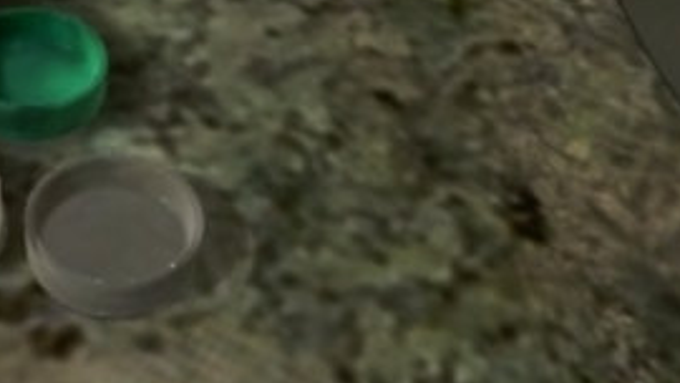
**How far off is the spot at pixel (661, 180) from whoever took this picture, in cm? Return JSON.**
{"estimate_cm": 27.1}

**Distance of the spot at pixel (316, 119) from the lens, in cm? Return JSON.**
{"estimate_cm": 26.3}

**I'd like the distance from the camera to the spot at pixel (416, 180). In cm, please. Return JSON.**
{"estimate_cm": 25.7}

